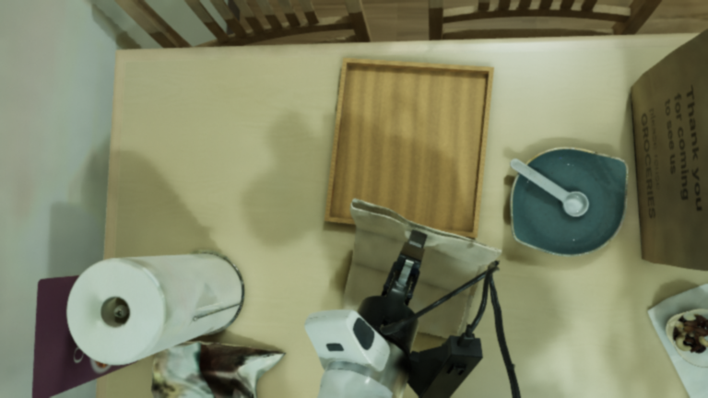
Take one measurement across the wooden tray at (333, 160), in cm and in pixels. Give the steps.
Actual span ≈ 28.3 cm
Edges: (327, 216), (345, 62)
Apparent span = sqrt((345 - 327)^2 + (216 - 62)^2) = 155 px
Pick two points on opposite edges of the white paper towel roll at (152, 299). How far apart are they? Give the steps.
Actual span ≈ 14.5 cm
Edges: (136, 257), (171, 347)
Apparent span = sqrt((171 - 136)^2 + (347 - 257)^2) = 97 px
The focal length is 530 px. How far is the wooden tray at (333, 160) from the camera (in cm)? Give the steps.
Distance from the camera = focal length * actual span / apparent span = 530 * 28.3 / 155 = 96.8 cm
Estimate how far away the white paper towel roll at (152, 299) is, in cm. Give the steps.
Distance from the camera = focal length * actual span / apparent span = 530 * 14.5 / 97 = 79.2 cm
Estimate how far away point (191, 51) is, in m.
1.049
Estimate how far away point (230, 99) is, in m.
1.029
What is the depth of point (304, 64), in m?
1.012
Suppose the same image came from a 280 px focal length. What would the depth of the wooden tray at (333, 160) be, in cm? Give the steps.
Distance from the camera = focal length * actual span / apparent span = 280 * 28.3 / 155 = 51.1 cm
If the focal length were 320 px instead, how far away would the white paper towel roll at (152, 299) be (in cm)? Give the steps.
Distance from the camera = focal length * actual span / apparent span = 320 * 14.5 / 97 = 47.8 cm
